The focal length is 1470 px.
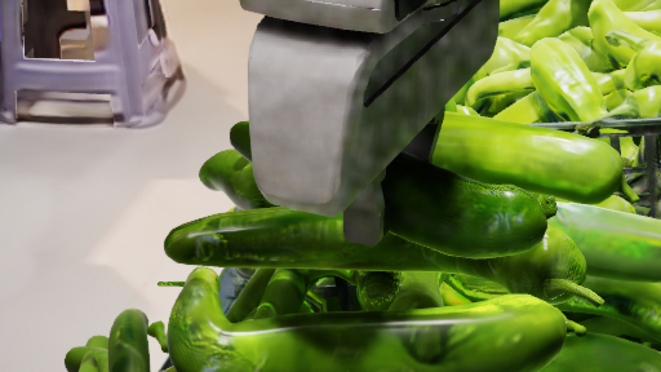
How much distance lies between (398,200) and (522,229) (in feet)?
0.188

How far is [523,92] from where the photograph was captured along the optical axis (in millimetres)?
1158

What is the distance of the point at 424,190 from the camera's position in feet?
2.180

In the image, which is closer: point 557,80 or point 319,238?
point 319,238

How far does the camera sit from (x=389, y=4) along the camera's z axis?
0.552 meters

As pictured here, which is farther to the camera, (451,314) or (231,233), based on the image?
(231,233)

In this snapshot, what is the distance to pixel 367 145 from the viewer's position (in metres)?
0.596

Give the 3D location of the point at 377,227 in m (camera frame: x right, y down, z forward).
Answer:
(0.021, 0.019, 0.656)

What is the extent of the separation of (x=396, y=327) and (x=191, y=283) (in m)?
0.096

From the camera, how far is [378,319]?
25.18 inches

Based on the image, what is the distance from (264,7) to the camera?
0.568 m

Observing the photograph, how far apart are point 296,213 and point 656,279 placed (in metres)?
0.185

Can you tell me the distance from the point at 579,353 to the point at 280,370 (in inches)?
8.83

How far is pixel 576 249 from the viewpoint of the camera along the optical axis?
0.706m

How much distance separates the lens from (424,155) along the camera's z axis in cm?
70.0

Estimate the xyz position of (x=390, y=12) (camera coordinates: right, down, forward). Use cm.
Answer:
(2.3, -6.5, 55.5)

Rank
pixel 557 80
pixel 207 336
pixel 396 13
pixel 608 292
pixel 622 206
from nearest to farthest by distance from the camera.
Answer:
pixel 396 13
pixel 207 336
pixel 608 292
pixel 622 206
pixel 557 80
